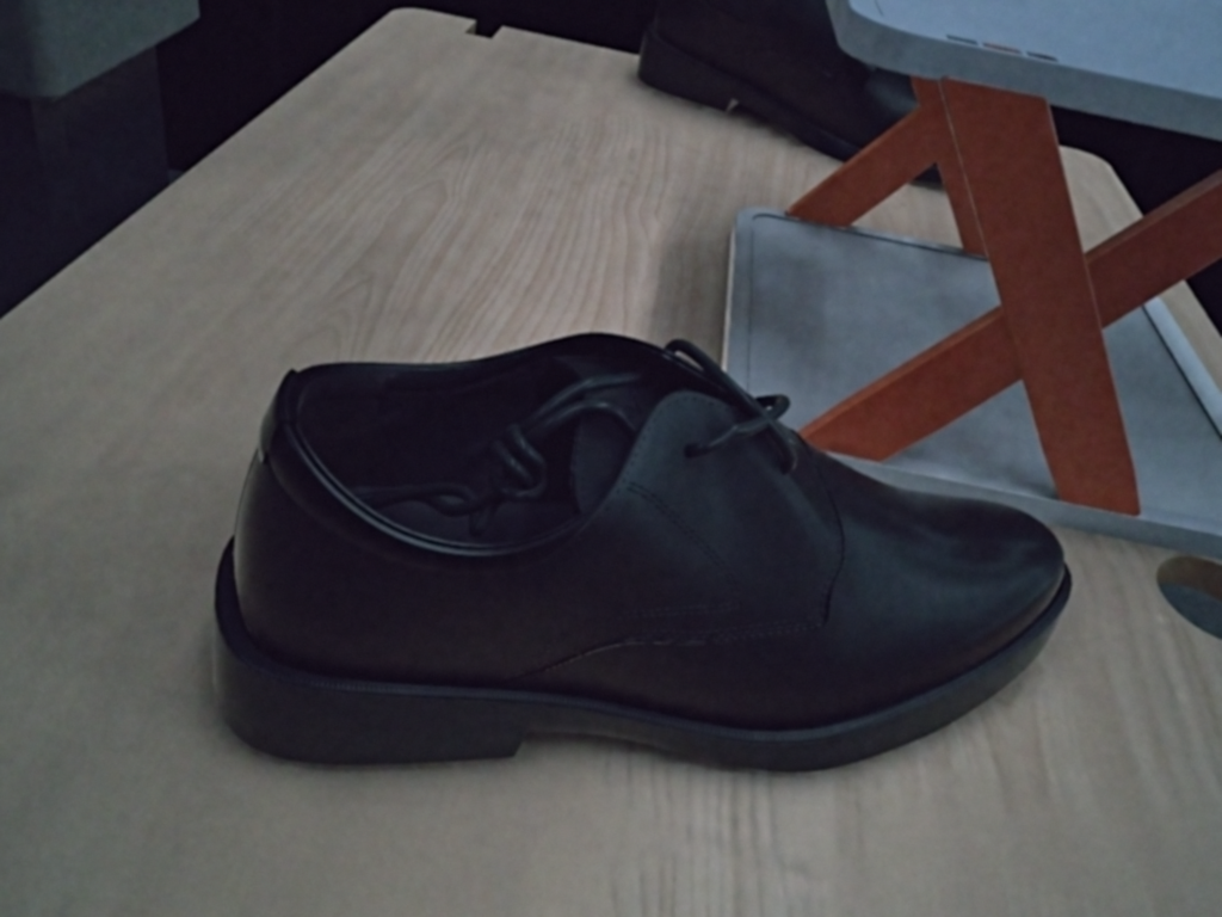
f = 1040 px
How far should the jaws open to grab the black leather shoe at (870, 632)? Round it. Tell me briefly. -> It measures about 0.12 m.
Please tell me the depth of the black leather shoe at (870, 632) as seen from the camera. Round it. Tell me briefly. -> It's roughly 0.31 m from the lens.
